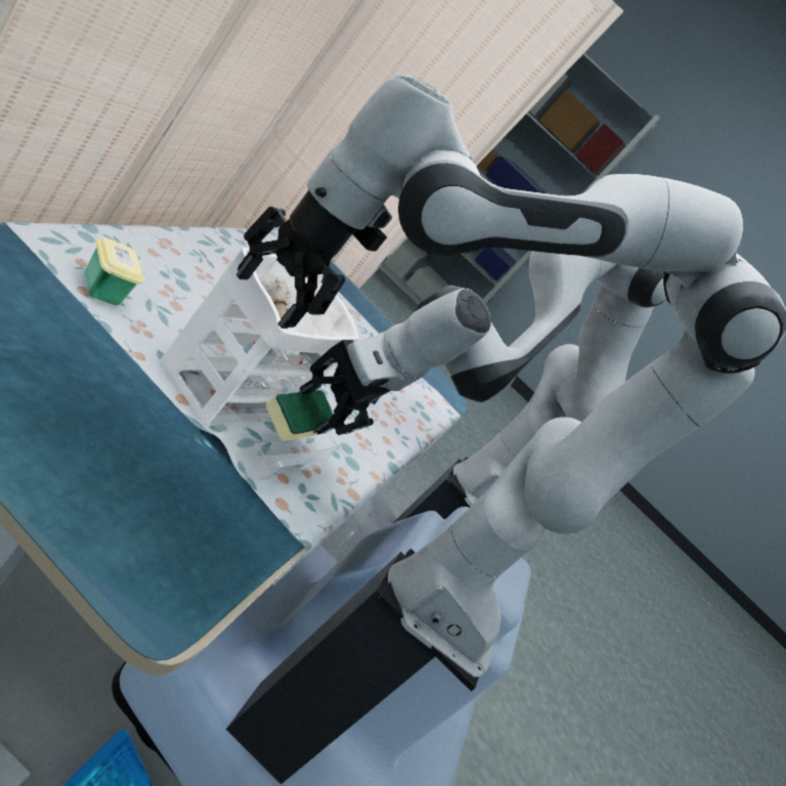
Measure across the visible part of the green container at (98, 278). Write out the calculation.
Actual span ≈ 8.5 cm
Edges: (87, 266), (124, 299)
Span in pixels = sqrt((124 - 87)^2 + (299 - 266)^2) = 50 px
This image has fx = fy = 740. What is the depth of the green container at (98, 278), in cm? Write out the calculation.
Distance from the camera = focal length * actual span / span in pixels = 740 * 8.5 / 50 = 125.8 cm
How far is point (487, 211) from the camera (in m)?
0.794
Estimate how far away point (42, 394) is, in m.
0.992
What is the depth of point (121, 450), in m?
1.016
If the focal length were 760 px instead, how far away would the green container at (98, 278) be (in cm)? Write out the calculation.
Distance from the camera = focal length * actual span / span in pixels = 760 * 8.5 / 50 = 129.2 cm
